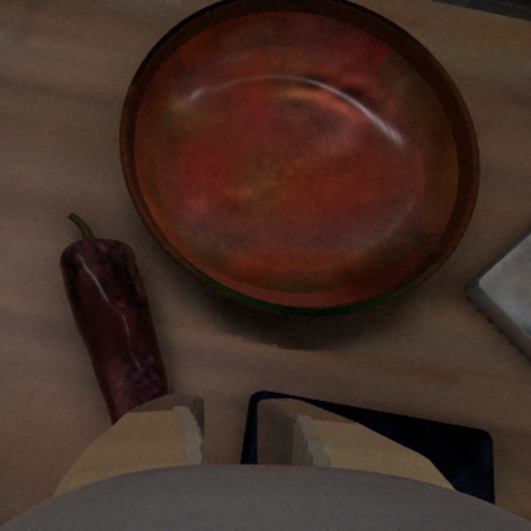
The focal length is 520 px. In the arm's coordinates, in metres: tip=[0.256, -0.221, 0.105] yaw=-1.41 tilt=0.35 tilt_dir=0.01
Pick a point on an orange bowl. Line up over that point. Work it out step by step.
Orange bowl: at (280, 132)
Spot straight below the gripper: (201, 424)
Gap right in the image ~ 0.053 m
Gap up in the image ~ 0.184 m
Image right, in the arm's axes = (cos(yaw), sin(yaw)) = (cos(-1.41), sin(-1.41)) = (0.160, -0.987)
Image up, in the arm's axes = (-sin(yaw), cos(yaw)) = (0.987, 0.160)
Move = gap right * image right + gap up * image up = 0.053 * (0.160, -0.987) + 0.184 * (0.987, 0.160) = (0.190, -0.023) m
Target = tip + move = (0.256, -0.221) + (0.190, -0.023) = (0.446, -0.244) m
Length of the move = sqrt(0.190**2 + (-0.023)**2) = 0.191 m
Lined up already (within 0.02 m)? 0.191 >= 0.02, so no
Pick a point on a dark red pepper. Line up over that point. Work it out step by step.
Dark red pepper: at (102, 323)
Spot straight below the gripper: (201, 424)
Gap right in the image ~ -0.054 m
Gap up in the image ~ 0.050 m
Image right, in the arm's axes = (cos(yaw), sin(yaw)) = (cos(-1.41), sin(-1.41)) = (0.160, -0.987)
Image up, in the arm's axes = (-sin(yaw), cos(yaw)) = (0.987, 0.160)
Move = gap right * image right + gap up * image up = -0.054 * (0.160, -0.987) + 0.050 * (0.987, 0.160) = (0.041, 0.061) m
Target = tip + move = (0.256, -0.221) + (0.041, 0.061) = (0.297, -0.160) m
Length of the move = sqrt(0.041**2 + 0.061**2) = 0.073 m
Lined up already (within 0.02 m)? 0.073 >= 0.02, so no
